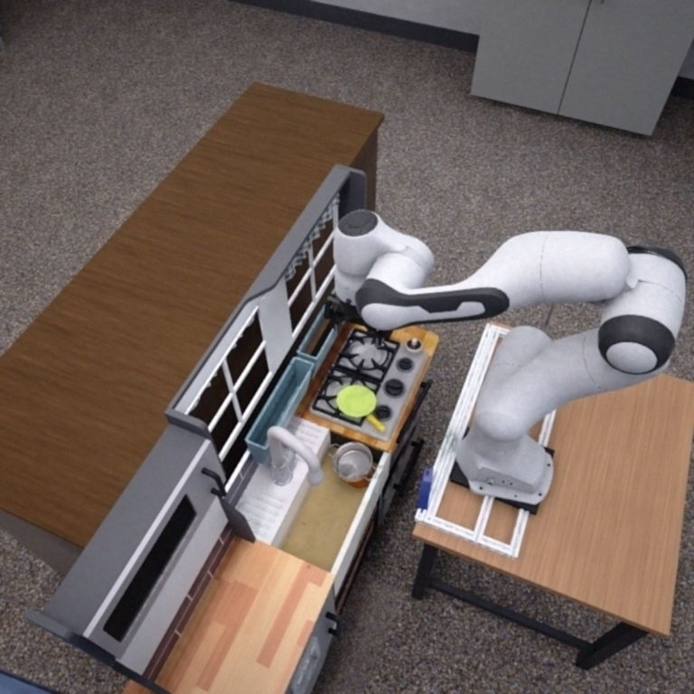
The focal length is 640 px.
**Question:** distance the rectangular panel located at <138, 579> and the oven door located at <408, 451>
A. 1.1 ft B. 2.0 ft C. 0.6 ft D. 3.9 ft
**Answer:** D

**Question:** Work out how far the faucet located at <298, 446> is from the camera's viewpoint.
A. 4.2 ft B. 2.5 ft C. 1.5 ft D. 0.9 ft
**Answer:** A

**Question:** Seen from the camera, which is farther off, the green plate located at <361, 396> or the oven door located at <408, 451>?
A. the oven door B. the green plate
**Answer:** A

